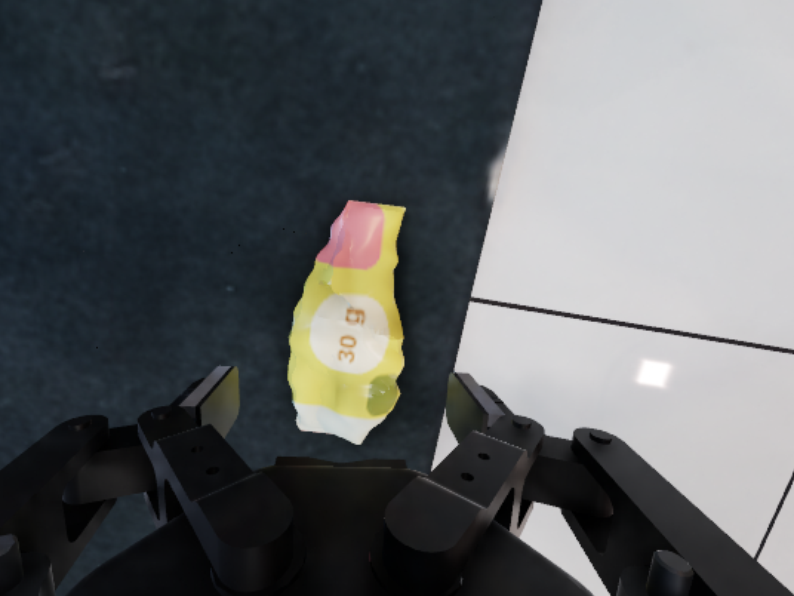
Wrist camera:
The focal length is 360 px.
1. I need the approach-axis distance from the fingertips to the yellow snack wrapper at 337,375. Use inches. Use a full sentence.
Along where the gripper points, the separation between its tips and the yellow snack wrapper is 1.5 in.
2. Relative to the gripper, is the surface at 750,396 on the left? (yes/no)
No.
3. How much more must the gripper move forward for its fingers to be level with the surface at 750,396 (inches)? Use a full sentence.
Along the gripper's pointing direction, the surface at 750,396 lies ahead of the fingertips by 2.4 in.
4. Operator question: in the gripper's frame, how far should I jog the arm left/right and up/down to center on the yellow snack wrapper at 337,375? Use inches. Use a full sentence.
The alignment correction needed for the yellow snack wrapper at 337,375 in the gripper frame is 0.2 in left and 0.5 in down.
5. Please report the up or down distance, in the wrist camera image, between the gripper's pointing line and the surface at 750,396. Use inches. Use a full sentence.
In the end effector frame, the vertical misalignment between the approach axis and the surface at 750,396 is 1.3 in down.
